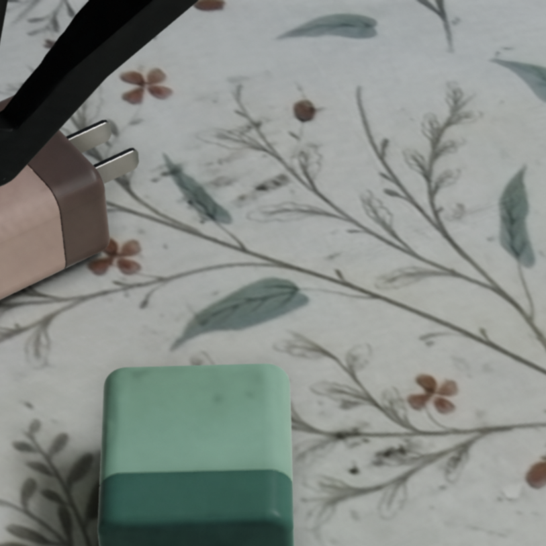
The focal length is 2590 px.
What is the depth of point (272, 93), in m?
0.664
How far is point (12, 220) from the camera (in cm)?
59.9
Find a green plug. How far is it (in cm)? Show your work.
Position in the image: (168, 465)
Edges: (98, 498), (292, 494)
Size in the image = √((292 − 98)² + (498 − 494)²) = 194 px
Real size ≈ 4.0 cm
Depth = focal length × real size ÷ size in the image = 2590 × 4.0 ÷ 194 = 53.4 cm
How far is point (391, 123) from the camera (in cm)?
65.4
